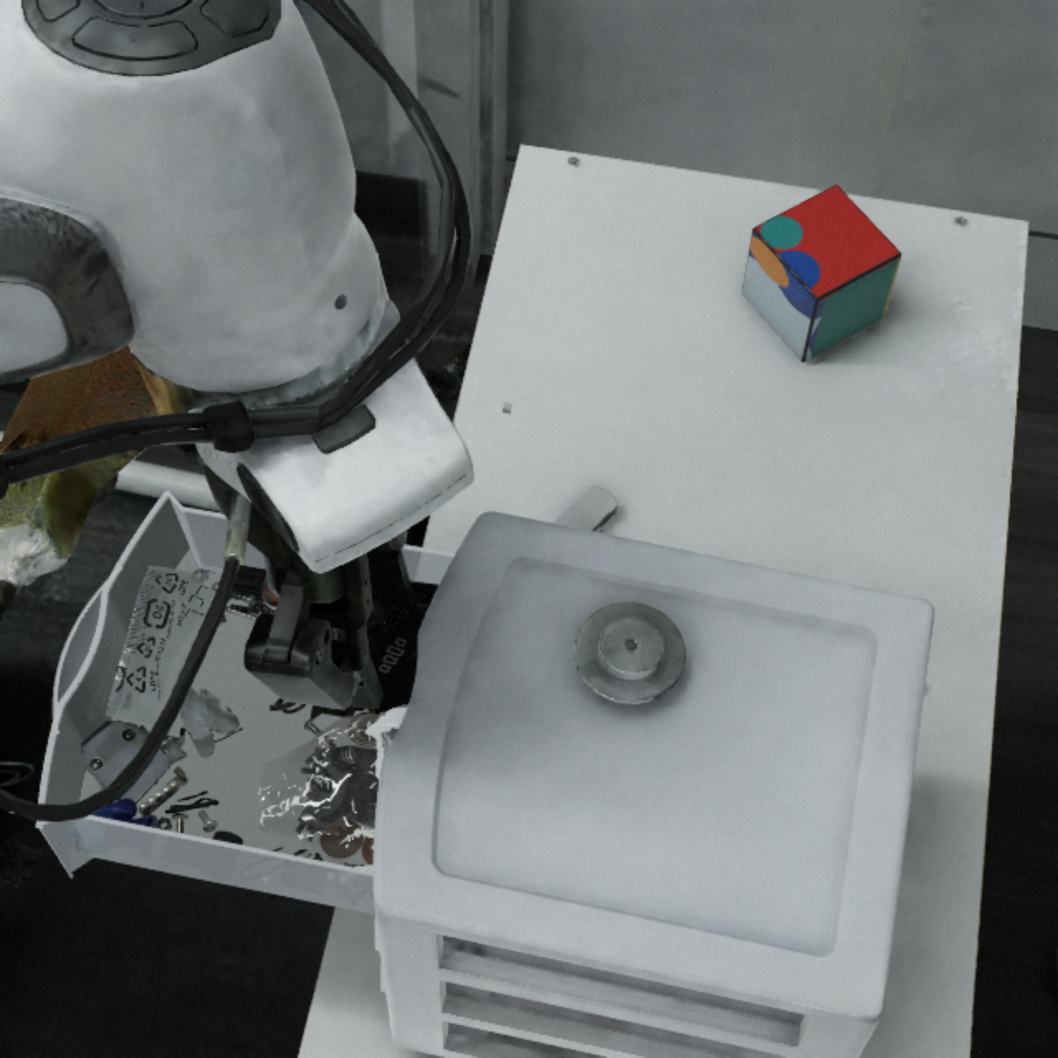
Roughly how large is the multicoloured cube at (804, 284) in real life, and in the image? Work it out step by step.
Actual size ≈ 8.0 cm
Edges: (764, 320), (874, 224)
Size in the image = √((874 − 764)² + (320 − 224)²) = 146 px
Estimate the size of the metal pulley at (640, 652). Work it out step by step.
Actual size ≈ 4.4 cm
Edges: (574, 652), (686, 652)
Size in the image = 686 − 574 = 112 px
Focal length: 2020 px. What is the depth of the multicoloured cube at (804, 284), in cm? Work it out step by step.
Depth = focal length × actual size / size in the image = 2020 × 8.0 / 146 = 110.7 cm
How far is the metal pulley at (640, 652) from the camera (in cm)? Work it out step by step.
Depth = focal length × actual size / size in the image = 2020 × 4.4 / 112 = 79.4 cm
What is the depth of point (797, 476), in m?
1.061
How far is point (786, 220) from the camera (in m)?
1.075
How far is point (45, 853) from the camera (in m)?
1.836
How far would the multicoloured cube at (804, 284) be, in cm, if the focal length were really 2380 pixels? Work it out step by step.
Depth = focal length × actual size / size in the image = 2380 × 8.0 / 146 = 130.4 cm
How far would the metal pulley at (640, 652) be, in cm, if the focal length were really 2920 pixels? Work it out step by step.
Depth = focal length × actual size / size in the image = 2920 × 4.4 / 112 = 114.7 cm
